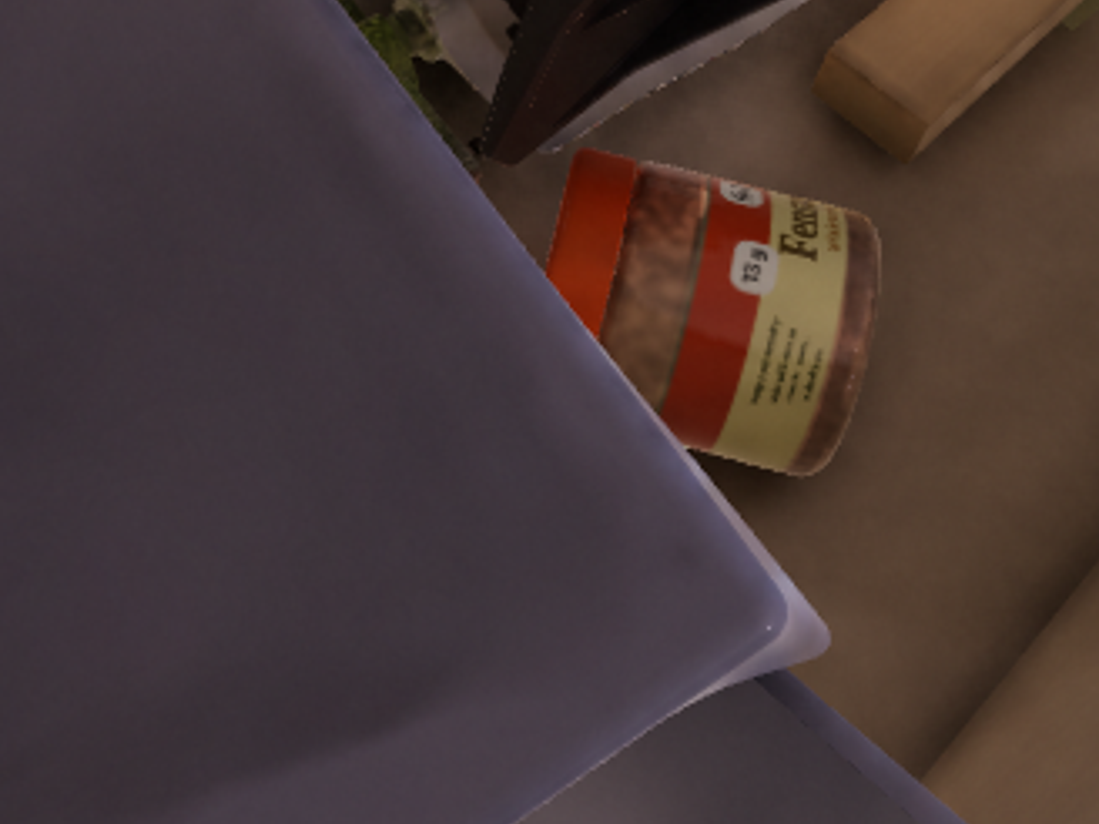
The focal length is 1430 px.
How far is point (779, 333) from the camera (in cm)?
22.0
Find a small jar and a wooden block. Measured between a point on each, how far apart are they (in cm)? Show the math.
Small jar: at (712, 343), depth ≈ 22.1 cm
Wooden block: at (956, 48), depth ≈ 28.9 cm
Difference in the image plane ≈ 8.2 cm
Depth difference = 28.9 − 22.1 = 6.8 cm
Total distance = √(difference in the image plane² + depth difference²) = √(8.2² + 6.8²) = 10.7 cm
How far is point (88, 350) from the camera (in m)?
0.116
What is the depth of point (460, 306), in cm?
10.7
